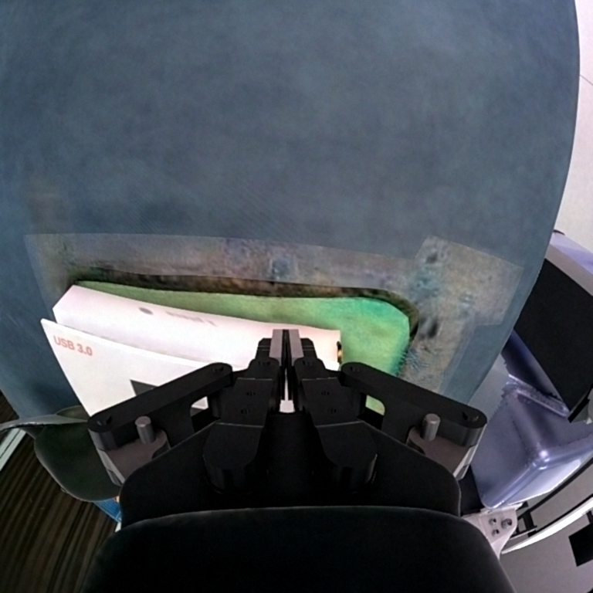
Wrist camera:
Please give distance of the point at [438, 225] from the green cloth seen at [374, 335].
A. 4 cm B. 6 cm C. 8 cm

C

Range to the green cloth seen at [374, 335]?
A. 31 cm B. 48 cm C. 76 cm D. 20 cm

D

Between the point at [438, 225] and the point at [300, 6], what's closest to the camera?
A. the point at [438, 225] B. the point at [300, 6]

B

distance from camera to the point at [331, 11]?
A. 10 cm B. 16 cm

A

